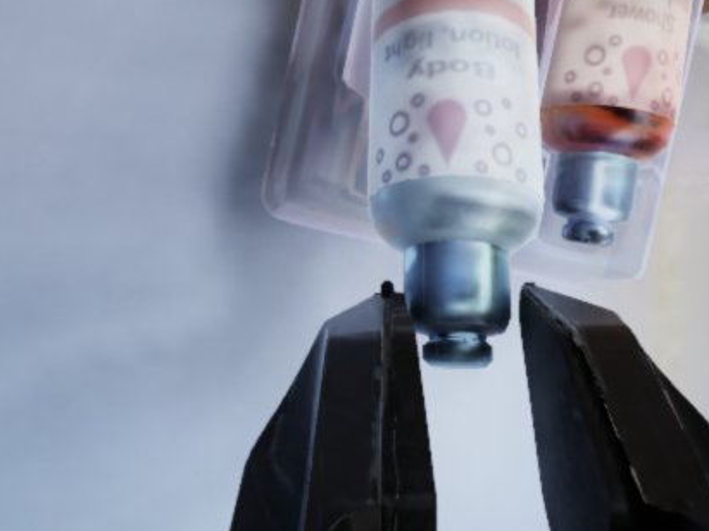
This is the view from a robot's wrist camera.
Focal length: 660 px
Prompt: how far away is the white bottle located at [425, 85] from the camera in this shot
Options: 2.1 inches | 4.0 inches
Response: 4.0 inches

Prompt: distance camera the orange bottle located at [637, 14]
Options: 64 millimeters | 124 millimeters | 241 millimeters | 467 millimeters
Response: 124 millimeters

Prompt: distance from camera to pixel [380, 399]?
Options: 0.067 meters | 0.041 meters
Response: 0.067 meters

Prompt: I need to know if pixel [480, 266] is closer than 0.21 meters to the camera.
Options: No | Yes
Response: Yes

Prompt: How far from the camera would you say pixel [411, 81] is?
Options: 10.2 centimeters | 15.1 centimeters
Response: 10.2 centimeters

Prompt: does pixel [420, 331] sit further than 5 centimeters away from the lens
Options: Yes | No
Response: Yes

